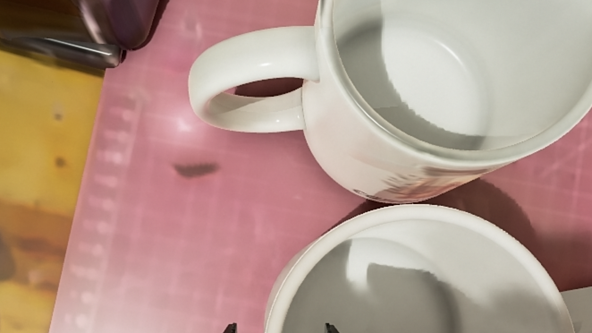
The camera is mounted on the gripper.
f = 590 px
<question>Relative distance to fingertips: is the dark case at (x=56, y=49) or the point at (x=456, y=116) closer?</question>
<answer>the point at (x=456, y=116)</answer>
<question>Relative distance to fingertips: is the white mug seen at (x=437, y=96) or the point at (x=260, y=127) closer?</question>
<answer>the point at (x=260, y=127)</answer>
